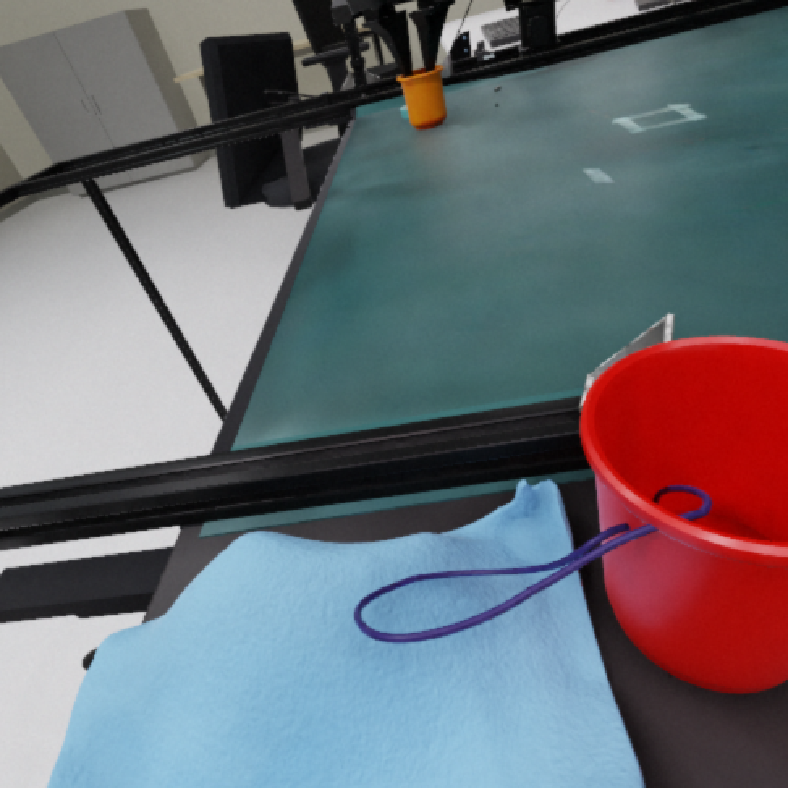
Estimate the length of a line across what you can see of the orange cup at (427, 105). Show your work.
Real span ≈ 8.1 cm
Endpoints: (418, 69), (433, 127)
Span in pixels = √((433 - 418)² + (127 - 69)²) = 60 px
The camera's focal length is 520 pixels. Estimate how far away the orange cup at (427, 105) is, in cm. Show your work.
Depth = focal length · real span / span in pixels = 520 · 8.1 / 60 = 70.2 cm
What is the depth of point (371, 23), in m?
0.61
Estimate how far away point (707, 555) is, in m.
0.10
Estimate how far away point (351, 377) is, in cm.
26.9
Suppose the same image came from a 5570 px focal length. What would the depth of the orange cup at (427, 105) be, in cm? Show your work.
Depth = focal length · real span / span in pixels = 5570 · 8.1 / 60 = 752.0 cm
